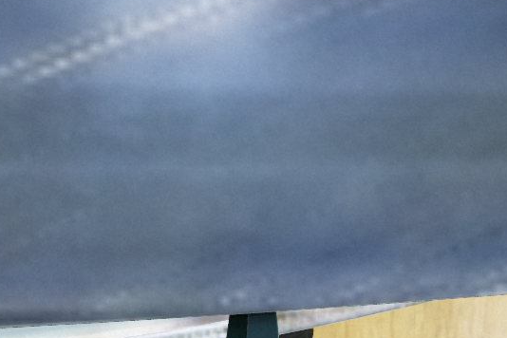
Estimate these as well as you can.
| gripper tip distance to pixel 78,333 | 3.5in |
